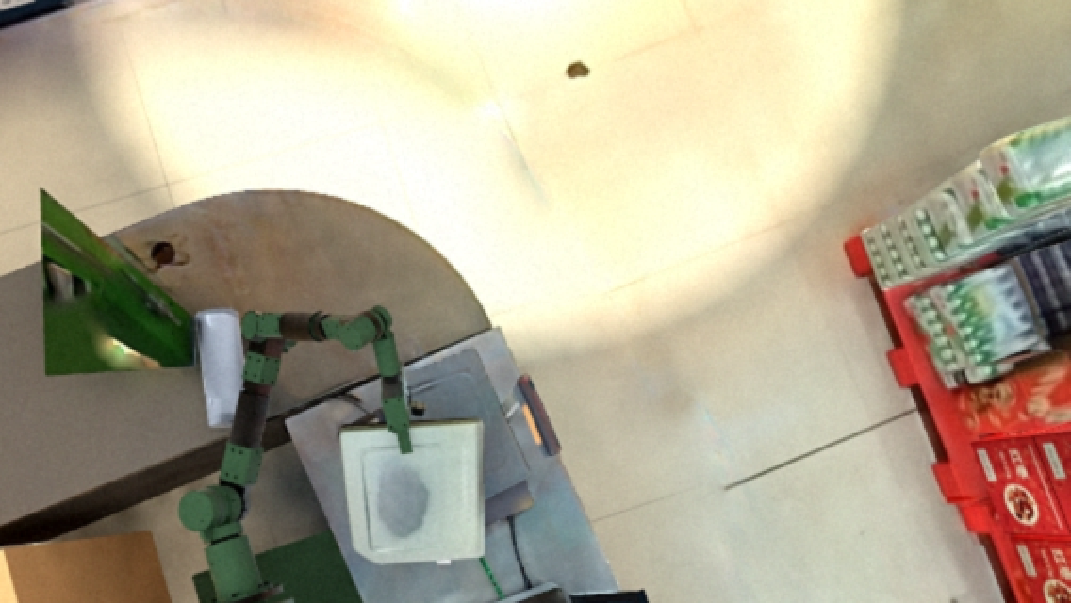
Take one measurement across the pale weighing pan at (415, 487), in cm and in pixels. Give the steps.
Actual size ≈ 29.1 cm
Opposite edges: (347, 494), (484, 488)
Size in pixels = √((484 − 347)² + (494 − 488)²) = 137 px
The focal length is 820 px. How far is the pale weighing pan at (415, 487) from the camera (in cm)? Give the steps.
Distance = focal length × actual size ÷ size in pixels = 820 × 29.1 ÷ 137 = 174.2 cm
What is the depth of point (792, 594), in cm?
287.9
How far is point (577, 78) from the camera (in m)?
3.041
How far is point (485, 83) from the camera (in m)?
3.025
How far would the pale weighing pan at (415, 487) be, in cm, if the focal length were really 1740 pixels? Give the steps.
Distance = focal length × actual size ÷ size in pixels = 1740 × 29.1 ÷ 137 = 369.6 cm
